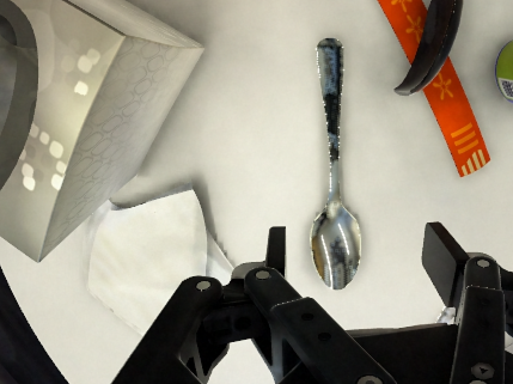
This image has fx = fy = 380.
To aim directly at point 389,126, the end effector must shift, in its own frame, up.
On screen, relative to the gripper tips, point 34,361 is lower.
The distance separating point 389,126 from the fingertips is 11.5 centimetres.
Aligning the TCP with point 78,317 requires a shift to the left.
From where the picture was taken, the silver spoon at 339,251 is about 28.0 centimetres away.
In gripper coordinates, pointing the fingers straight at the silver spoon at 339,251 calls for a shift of 0.8 centimetres right and 6.2 centimetres down.
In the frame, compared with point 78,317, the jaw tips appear higher.
